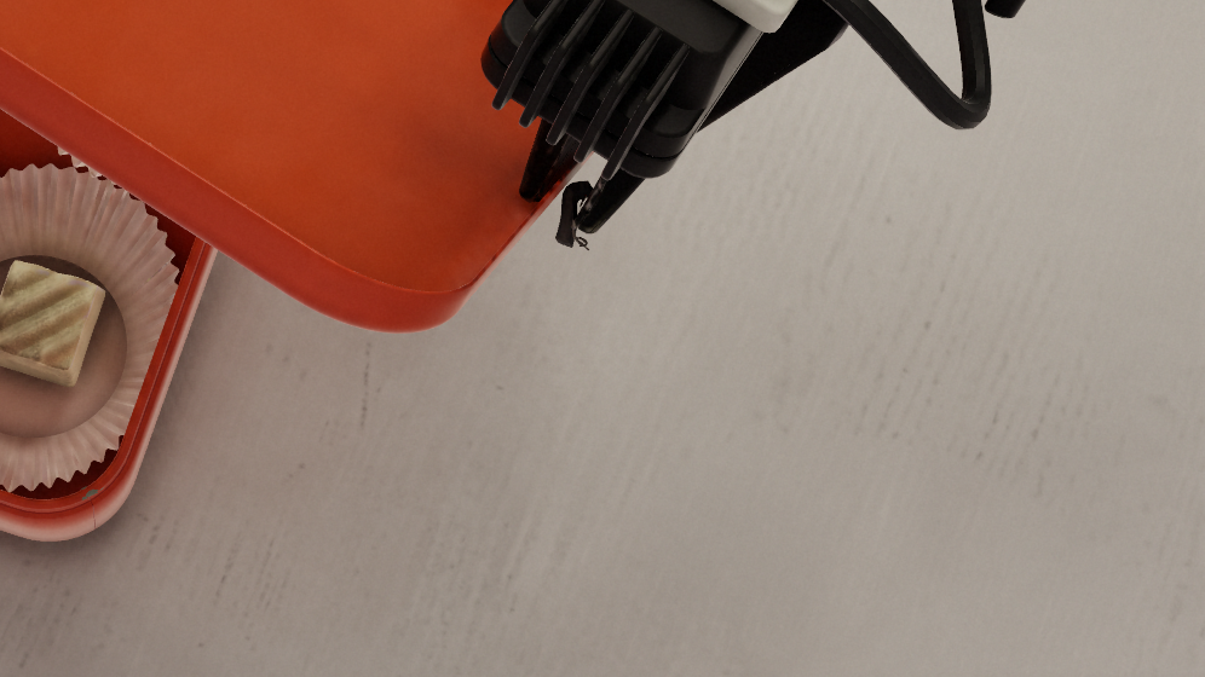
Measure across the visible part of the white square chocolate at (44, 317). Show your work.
True span ≈ 2.7 cm
Opposite edges: (26, 373), (59, 273)
Span in the image = √((59 − 26)² + (373 − 273)²) = 105 px
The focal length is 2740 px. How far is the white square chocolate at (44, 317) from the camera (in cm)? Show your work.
Depth = focal length × true span ÷ span in the image = 2740 × 2.7 ÷ 105 = 70.5 cm
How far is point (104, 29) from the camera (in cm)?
51.6
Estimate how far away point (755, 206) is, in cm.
73.1
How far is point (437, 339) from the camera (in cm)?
71.3
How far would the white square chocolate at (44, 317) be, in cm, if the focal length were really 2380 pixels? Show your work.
Depth = focal length × true span ÷ span in the image = 2380 × 2.7 ÷ 105 = 61.2 cm
